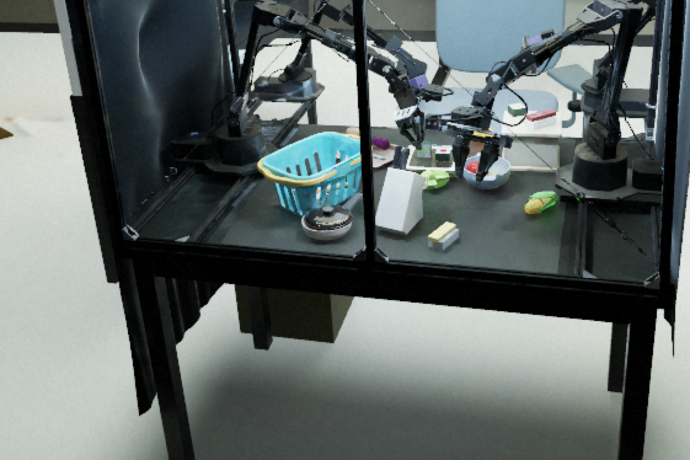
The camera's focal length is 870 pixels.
distance from camera to the white knife block @ (404, 210)?
[A] 3.94 m
[B] 1.96 m
[C] 2.78 m
[D] 1.38 m
Answer: B
How wide does the white knife block @ (404, 210) measure?
[A] 0.10 m
[B] 0.05 m
Answer: A
Estimate the real-world distance between the teal basket @ (330, 172) and the small toy pan @ (338, 217).
[A] 0.16 m
[B] 0.11 m
Answer: B
